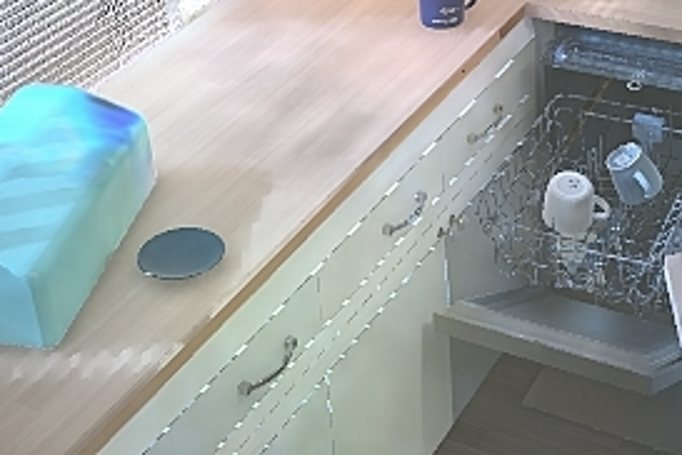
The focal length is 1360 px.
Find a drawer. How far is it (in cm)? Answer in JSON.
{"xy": [420, 193], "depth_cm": 251.4}
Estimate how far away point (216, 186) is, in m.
2.280
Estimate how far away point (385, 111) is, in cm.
247.4
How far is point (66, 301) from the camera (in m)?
1.945
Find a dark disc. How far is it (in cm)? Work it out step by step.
Location: (156, 253)
Endpoints: (137, 253), (224, 253)
Apparent span = 224 - 137 = 87 px
Actual span ≈ 13.6 cm
Depth = focal length × actual span / apparent span = 1360 × 13.6 / 87 = 212.6 cm
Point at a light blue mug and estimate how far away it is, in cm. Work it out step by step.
Location: (640, 173)
Endpoints: (621, 147), (647, 199)
Apparent span = √((647 - 621)² + (199 - 147)²) = 58 px
Actual span ≈ 11.5 cm
Depth = focal length × actual span / apparent span = 1360 × 11.5 / 58 = 269.7 cm
